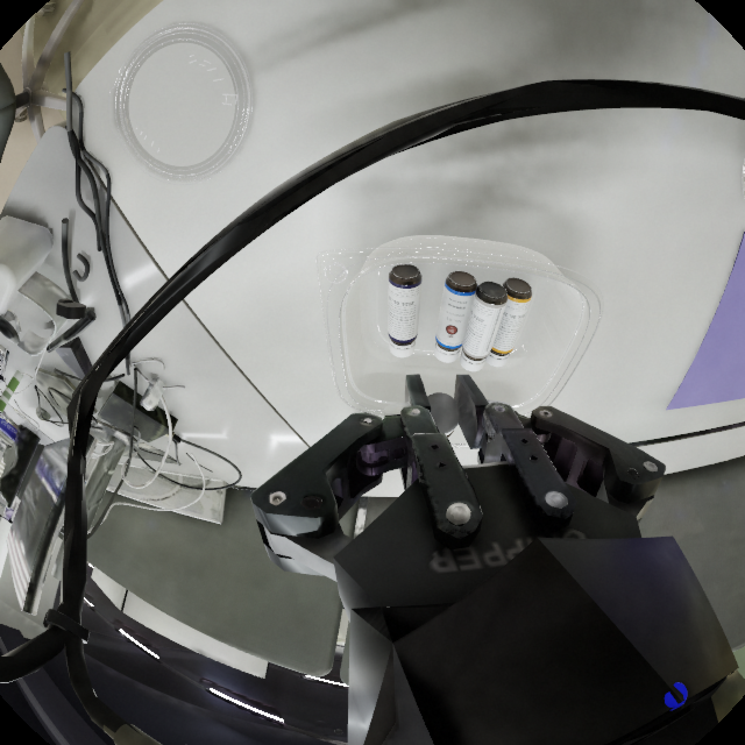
Seen from the wrist camera, the white bottle located at x=484, y=309 is offset from the fingertips by 4 centimetres right.
Lining up the fingers on the clear round lid located at x=186, y=139 means moving them 16 centimetres left and 16 centimetres up.
The remaining forward travel before the fingers are even with the clear round lid located at x=186, y=139 is 7 centimetres.
For the arm to point straight at the white bottle located at x=484, y=309, its up/down shift in the gripper's own frame is 3 centimetres up.
